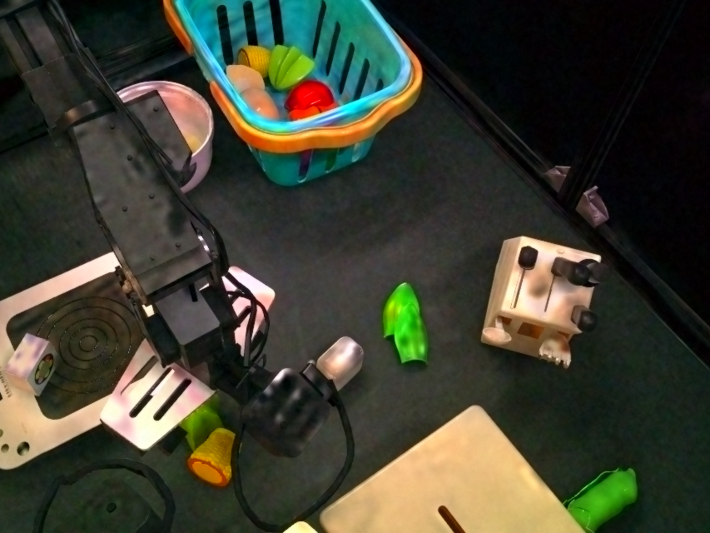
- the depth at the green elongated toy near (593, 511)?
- 66.8 cm
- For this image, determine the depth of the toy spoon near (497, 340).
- 67.9 cm
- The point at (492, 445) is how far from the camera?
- 61.5 cm
